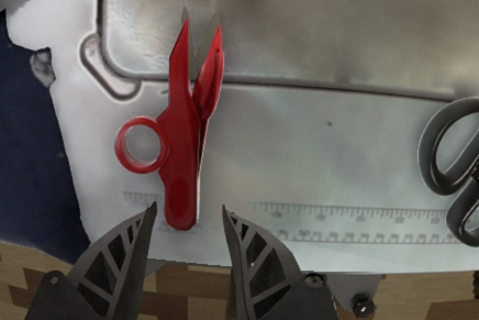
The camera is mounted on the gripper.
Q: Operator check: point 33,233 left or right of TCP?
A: left
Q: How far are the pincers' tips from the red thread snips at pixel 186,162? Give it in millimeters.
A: 30
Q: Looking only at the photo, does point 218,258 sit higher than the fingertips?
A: no
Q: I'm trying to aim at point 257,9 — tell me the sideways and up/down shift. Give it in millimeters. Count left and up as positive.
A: (-31, 79)
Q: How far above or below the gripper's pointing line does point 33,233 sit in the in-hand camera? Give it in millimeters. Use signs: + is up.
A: -48
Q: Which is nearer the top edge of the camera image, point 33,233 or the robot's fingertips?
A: the robot's fingertips
